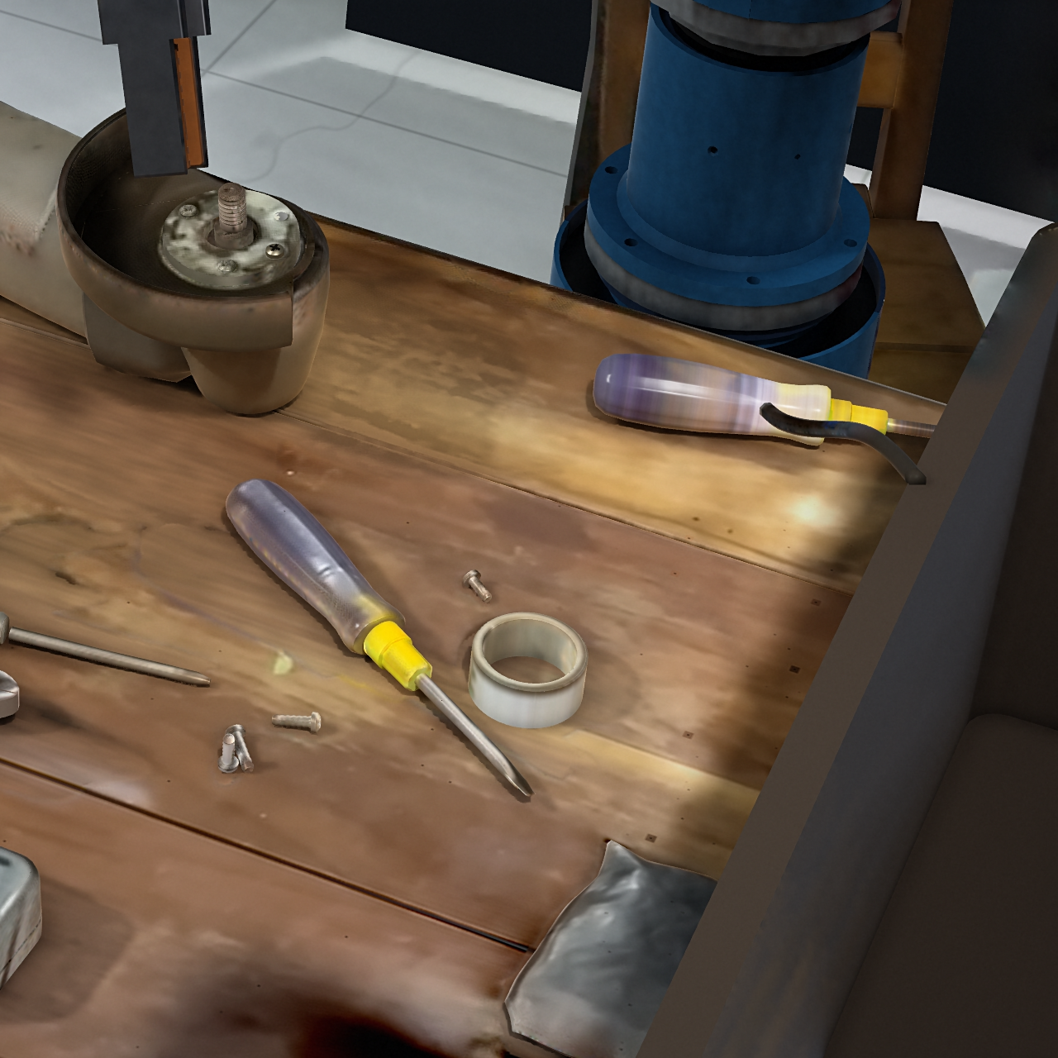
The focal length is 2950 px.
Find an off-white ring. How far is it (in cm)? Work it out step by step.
Pixel: (568, 657)
Endpoints: (470, 663), (585, 677)
Apparent size = √((585 - 470)² + (677 - 663)²) = 116 px
Physical size ≈ 3.9 cm
Distance = focal length × physical size / apparent size = 2950 × 3.9 / 116 = 99.2 cm
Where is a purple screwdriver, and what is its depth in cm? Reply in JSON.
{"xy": [291, 534], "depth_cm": 103.0}
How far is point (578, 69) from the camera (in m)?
2.720
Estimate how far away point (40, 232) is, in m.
1.092
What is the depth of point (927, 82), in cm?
206.1
